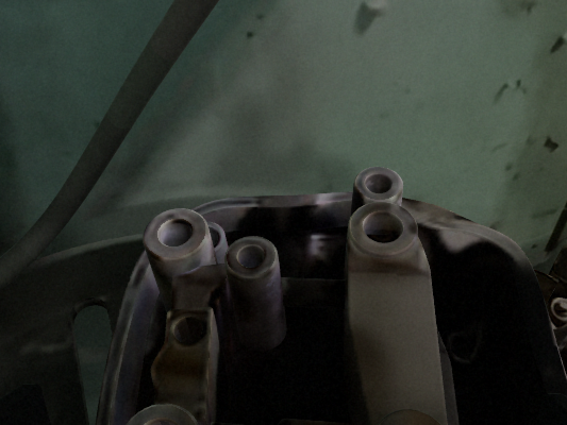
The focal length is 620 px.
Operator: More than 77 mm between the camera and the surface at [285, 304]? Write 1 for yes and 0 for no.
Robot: 1
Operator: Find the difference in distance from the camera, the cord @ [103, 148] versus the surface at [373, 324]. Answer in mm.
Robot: about 67 mm
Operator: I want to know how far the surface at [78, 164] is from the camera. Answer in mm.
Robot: about 212 mm
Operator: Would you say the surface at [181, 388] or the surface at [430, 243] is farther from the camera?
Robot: the surface at [430, 243]
